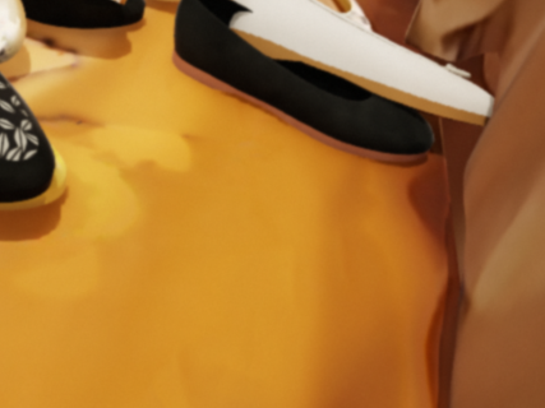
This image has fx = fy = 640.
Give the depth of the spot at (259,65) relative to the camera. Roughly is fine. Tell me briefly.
About 48 cm.

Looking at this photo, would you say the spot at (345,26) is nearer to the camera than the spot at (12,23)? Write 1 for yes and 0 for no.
0

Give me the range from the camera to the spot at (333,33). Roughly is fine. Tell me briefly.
50 cm, roughly.

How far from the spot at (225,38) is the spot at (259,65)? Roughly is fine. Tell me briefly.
~3 cm

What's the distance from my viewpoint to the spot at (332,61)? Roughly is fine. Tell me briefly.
About 50 cm from the camera.

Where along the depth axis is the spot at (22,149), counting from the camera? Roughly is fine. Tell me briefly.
32 cm from the camera.

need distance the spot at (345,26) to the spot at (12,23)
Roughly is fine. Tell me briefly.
Straight line: 25 cm.

